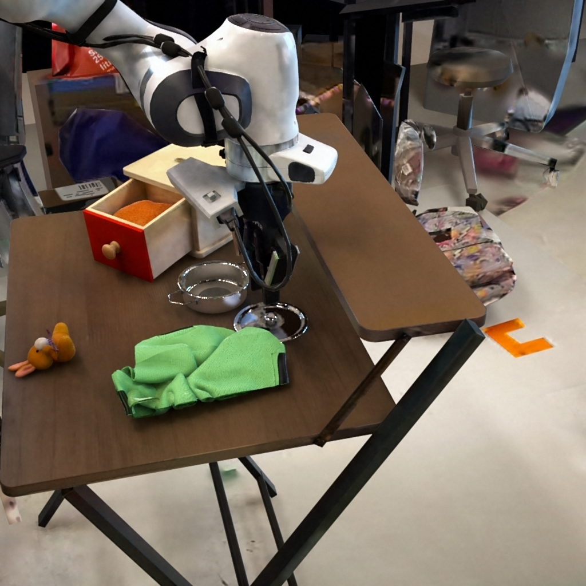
Q: What's farther from the viewpoint: the silver pot at x=215, y=289 or the orange plush toy at x=55, y=351?
A: silver pot
Q: Estimate depth: the green cloth at x=225, y=353. Answer in meters.
A: 1.07
Q: Report the depth value at the surface at x=368, y=528. Answer in meters.
A: 1.83
Q: How far does the silver pot at x=215, y=289 sit from the green cloth at x=225, y=353 (meters)?
A: 0.21
Q: the camera and the surface at x=20, y=403 more than 0.6 metres apart?
A: Yes
Q: What's the distance from my viewpoint to the surface at x=56, y=236 (meters)?
A: 1.40
Q: Tell me how far into the scene the surface at x=291, y=325 sits, measured from the camera. Answer in meters.
A: 1.18
Q: Between the surface at x=477, y=321 and the surface at x=478, y=450, which is further from where the shot was taken?
A: surface at x=478, y=450
